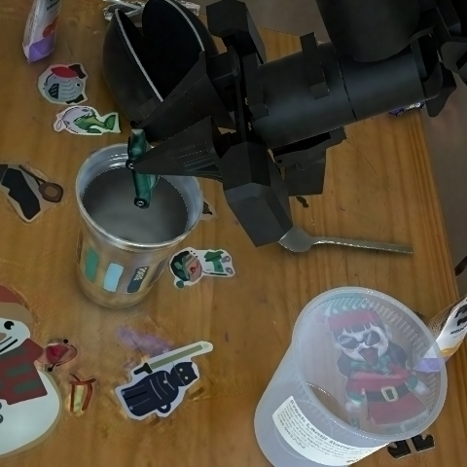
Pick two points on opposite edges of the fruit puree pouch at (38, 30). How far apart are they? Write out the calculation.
Physical size ~ 3.3 cm
Opposite edges: (25, 29), (56, 33)
Apparent size = sqrt((56 - 25)**2 + (33 - 29)**2) = 31 px
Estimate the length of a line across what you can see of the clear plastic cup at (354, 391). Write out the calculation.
Physical size ~ 11.2 cm
Opposite edges: (282, 358), (429, 426)
Apparent size = sqrt((429 - 282)**2 + (426 - 358)**2) = 162 px
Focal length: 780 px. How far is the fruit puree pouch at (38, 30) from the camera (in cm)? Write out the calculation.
Distance from the camera = focal length * physical size / apparent size = 780 * 3.3 / 31 = 83.0 cm
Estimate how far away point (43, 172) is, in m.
0.724
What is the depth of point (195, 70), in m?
0.540
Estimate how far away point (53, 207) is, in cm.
70.6
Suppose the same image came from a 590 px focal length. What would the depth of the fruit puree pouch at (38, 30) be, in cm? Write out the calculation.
Distance from the camera = focal length * physical size / apparent size = 590 * 3.3 / 31 = 62.8 cm
